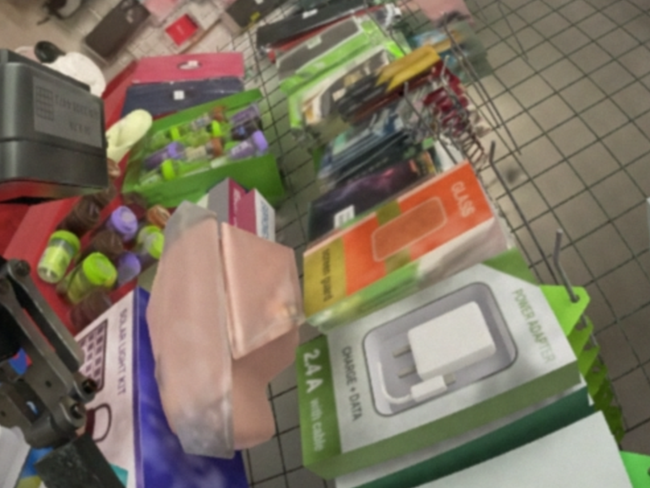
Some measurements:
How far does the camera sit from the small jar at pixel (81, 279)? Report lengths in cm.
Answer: I'd estimate 58.4 centimeters.
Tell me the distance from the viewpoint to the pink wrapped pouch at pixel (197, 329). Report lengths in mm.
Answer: Close to 385 millimeters.
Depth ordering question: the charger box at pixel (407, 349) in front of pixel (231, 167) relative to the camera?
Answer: yes
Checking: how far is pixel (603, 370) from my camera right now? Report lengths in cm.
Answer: Looks like 30.6 centimeters.
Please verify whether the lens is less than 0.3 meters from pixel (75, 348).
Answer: yes
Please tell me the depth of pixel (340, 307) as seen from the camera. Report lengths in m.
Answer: Its depth is about 0.400 meters.
